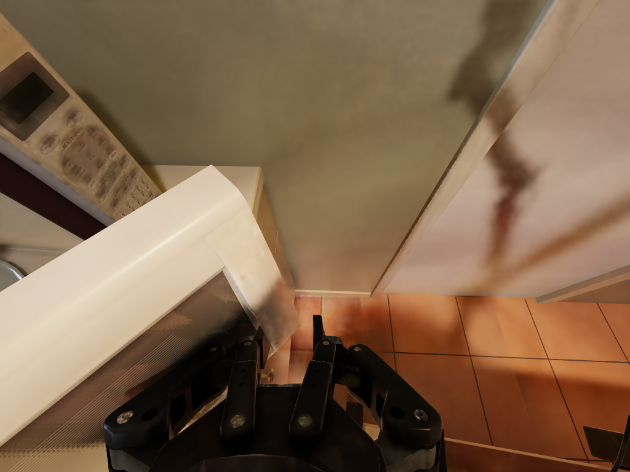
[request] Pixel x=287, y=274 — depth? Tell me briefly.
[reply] Estimated at 952 millimeters.
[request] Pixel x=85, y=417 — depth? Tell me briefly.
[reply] Estimated at 106 millimeters.
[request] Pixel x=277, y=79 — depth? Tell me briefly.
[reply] Estimated at 365 millimeters.
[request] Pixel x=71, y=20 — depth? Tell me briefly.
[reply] Estimated at 313 millimeters.
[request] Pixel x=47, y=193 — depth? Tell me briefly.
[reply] Estimated at 271 millimeters.
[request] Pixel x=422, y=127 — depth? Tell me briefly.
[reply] Estimated at 424 millimeters.
